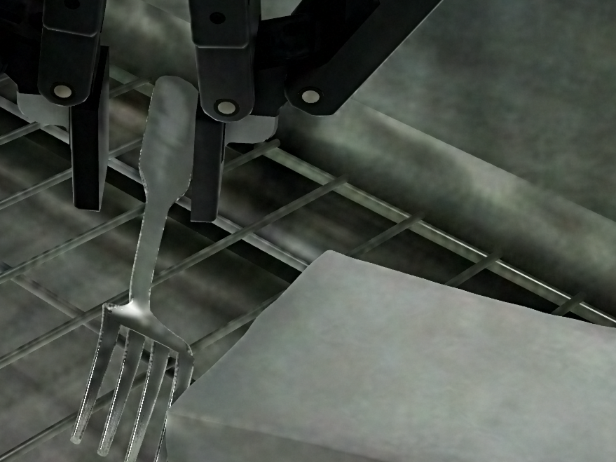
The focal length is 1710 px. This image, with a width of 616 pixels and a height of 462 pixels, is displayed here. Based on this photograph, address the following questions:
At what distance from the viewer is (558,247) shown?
47.8cm

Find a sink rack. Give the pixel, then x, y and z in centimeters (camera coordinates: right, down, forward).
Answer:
(493, 259), at (5.0, 0.8, 46.5)

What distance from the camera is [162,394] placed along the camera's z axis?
451 mm

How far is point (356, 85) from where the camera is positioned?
1.238 feet

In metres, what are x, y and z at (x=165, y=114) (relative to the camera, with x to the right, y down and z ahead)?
(-0.042, -0.034, 0.500)

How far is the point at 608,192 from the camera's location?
0.463 m

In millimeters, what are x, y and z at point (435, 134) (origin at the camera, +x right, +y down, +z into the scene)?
(37, -28, 495)

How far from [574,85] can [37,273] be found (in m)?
0.161

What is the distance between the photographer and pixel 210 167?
404 millimetres

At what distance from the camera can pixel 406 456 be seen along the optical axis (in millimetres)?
358

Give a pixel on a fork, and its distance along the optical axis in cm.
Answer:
(177,129), 49.7 cm

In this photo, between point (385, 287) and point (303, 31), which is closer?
point (303, 31)

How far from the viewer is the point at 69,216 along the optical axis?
0.519 m

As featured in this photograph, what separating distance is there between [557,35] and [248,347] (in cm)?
13.2

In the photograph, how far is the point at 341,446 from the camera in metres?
0.360

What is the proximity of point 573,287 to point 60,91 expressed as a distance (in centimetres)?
16.5

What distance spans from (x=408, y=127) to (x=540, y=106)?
0.048 metres

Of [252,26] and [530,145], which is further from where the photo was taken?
[530,145]
